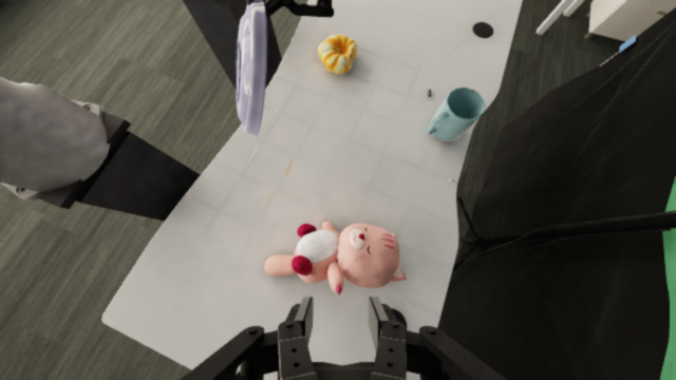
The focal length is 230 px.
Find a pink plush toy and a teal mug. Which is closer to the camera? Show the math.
Pink plush toy: pixel (315, 263), depth ≈ 38.5 cm
Teal mug: pixel (448, 122), depth ≈ 47.7 cm
Comparison: 38.5 < 47.7
Closer to the camera: pink plush toy
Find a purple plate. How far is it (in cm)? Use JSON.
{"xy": [246, 76], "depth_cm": 29.5}
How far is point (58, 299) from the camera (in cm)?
107.1
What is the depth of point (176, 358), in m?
0.413
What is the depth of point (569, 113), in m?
0.827
